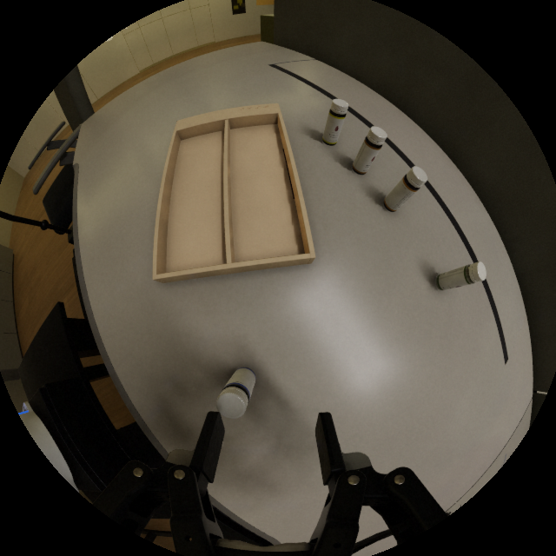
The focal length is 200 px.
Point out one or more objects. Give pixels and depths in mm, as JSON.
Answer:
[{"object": "light wooden box", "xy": [216, 228], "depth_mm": 227}, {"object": "white bottle", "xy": [240, 380], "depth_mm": 156}, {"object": "chair", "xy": [60, 211], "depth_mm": 512}]

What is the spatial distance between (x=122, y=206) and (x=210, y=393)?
0.30 m

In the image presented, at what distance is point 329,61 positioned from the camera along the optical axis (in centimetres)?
33.3

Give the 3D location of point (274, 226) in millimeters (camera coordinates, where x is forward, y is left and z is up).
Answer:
(229, 4, 60)

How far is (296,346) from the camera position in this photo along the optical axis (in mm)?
208

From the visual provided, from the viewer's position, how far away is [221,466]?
17.3 cm

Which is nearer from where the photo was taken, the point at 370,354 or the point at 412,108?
the point at 370,354

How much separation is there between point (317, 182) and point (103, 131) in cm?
57.6

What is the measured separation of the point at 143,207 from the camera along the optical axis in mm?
237

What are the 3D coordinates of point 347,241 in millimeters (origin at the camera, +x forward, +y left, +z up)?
(231, -83, 45)

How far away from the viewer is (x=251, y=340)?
0.21 meters

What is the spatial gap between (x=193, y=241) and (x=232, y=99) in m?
0.32

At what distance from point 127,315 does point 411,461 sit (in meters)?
0.47

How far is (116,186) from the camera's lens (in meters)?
0.25

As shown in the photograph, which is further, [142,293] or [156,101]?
[156,101]

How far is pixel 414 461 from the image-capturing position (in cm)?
17.0

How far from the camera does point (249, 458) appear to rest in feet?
0.58

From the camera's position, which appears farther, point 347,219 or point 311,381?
point 347,219
